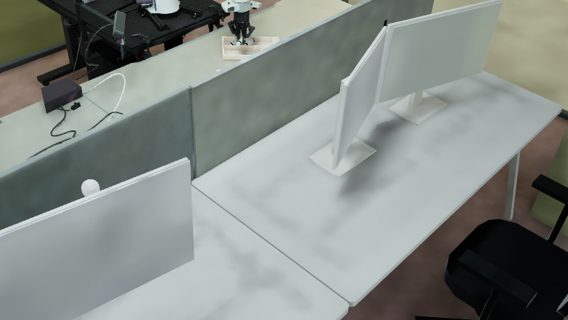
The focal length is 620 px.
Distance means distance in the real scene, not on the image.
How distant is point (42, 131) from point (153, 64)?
656 millimetres

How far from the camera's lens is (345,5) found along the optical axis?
3508mm

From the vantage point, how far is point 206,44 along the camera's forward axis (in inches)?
121.18

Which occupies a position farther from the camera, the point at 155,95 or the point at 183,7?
the point at 183,7

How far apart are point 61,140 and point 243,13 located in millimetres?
991

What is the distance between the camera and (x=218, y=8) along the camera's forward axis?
3.250m

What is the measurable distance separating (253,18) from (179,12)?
0.394 m

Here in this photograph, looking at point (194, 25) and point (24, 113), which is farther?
point (194, 25)

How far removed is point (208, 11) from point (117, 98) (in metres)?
0.864

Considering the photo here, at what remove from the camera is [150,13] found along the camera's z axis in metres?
3.155

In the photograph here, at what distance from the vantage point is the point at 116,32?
242.9 cm

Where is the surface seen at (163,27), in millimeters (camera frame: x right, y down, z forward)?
(-604, -659, 3074)

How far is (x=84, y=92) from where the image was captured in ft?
8.860

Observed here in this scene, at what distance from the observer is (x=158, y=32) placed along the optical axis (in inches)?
121.13

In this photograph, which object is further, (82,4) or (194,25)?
(194,25)

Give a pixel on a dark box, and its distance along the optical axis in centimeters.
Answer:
(54, 92), 260.0 centimeters

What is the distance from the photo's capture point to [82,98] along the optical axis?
2.661m

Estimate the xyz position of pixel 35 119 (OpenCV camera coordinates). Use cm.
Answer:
(-102.0, -16.6, 253.0)
